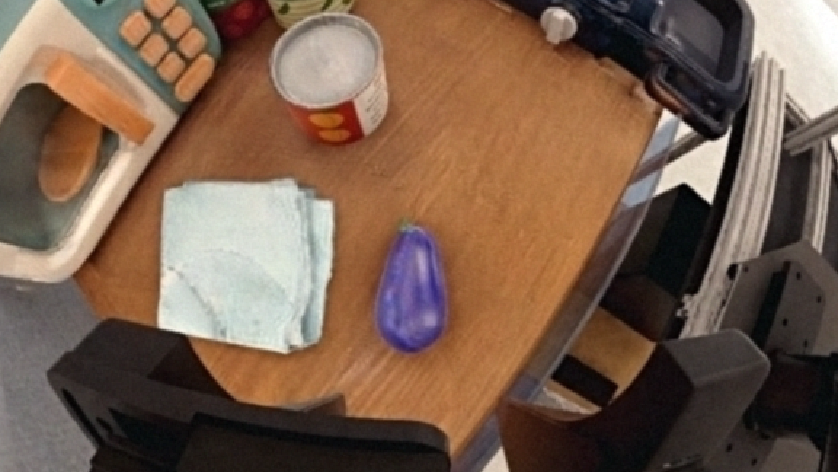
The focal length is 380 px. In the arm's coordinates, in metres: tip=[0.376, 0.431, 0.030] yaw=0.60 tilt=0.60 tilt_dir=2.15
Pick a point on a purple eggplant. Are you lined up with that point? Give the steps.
Purple eggplant: at (413, 267)
Where the gripper would land if it went straight down: (420, 371)
Gap right in the picture ≈ -0.004 m
Gap up in the picture ≈ 0.061 m
Picture right, in the arm's axes = (cos(yaw), sin(yaw)) = (cos(0.60), sin(0.60)) = (0.825, 0.565)
Picture up, in the arm's axes = (-sin(yaw), cos(yaw)) = (-0.565, 0.825)
Move = gap right × picture right + gap up × picture up = -0.004 × (0.825, 0.565) + 0.061 × (-0.565, 0.825) = (-0.038, 0.048) m
Goal = tip + move = (0.376, 0.431) + (-0.038, 0.048) = (0.338, 0.479) m
Distance to move = √((-0.038)² + 0.048²) = 0.061 m
Lined up (within 0.02 m)? 0.061 ≥ 0.02, so no
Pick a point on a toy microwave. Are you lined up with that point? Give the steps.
Toy microwave: at (111, 69)
Where the gripper would land if it went straight down: (420, 371)
Gap right in the picture ≈ -0.185 m
Gap up in the picture ≈ 0.155 m
Picture right, in the arm's axes = (cos(yaw), sin(yaw)) = (cos(0.60), sin(0.60)) = (0.825, 0.565)
Picture up, in the arm's axes = (-sin(yaw), cos(yaw)) = (-0.565, 0.825)
Move = gap right × picture right + gap up × picture up = -0.185 × (0.825, 0.565) + 0.155 × (-0.565, 0.825) = (-0.240, 0.023) m
Goal = tip + move = (0.376, 0.431) + (-0.240, 0.023) = (0.136, 0.454) m
Distance to move = √((-0.240)² + 0.023²) = 0.241 m
Lined up (within 0.02 m)? 0.241 ≥ 0.02, so no
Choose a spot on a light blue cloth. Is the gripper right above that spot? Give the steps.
Light blue cloth: at (214, 287)
Where the gripper would land if it went straight down: (420, 371)
Gap right in the picture ≈ -0.132 m
Gap up in the picture ≈ 0.042 m
Picture right, in the arm's axes = (cos(yaw), sin(yaw)) = (cos(0.60), sin(0.60)) = (0.825, 0.565)
Picture up, in the arm's axes = (-sin(yaw), cos(yaw)) = (-0.565, 0.825)
Move = gap right × picture right + gap up × picture up = -0.132 × (0.825, 0.565) + 0.042 × (-0.565, 0.825) = (-0.133, -0.040) m
Goal = tip + move = (0.376, 0.431) + (-0.133, -0.040) = (0.243, 0.391) m
Distance to move = √((-0.133)² + (-0.040)²) = 0.139 m
Lined up (within 0.02 m)? 0.139 ≥ 0.02, so no
